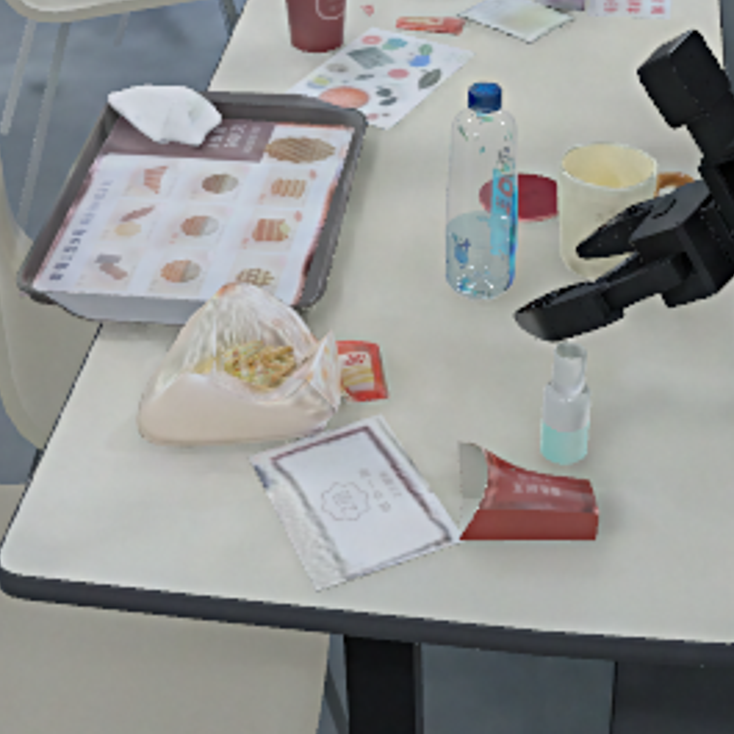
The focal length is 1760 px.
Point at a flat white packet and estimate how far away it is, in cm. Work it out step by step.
Location: (361, 472)
Edges: (282, 525), (421, 476)
Size in pixels = sqrt((421 - 282)**2 + (525 - 476)**2) = 147 px
Actual size ~ 12.5 cm
Distance from the camera = focal length * actual size / size in pixels = 1760 * 12.5 / 147 = 149.7 cm
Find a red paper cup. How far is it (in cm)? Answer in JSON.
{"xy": [325, 9], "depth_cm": 204.8}
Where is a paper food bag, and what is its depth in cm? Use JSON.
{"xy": [198, 389], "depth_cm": 146.7}
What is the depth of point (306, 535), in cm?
139.3
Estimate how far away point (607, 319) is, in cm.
115.9
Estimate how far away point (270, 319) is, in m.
1.56
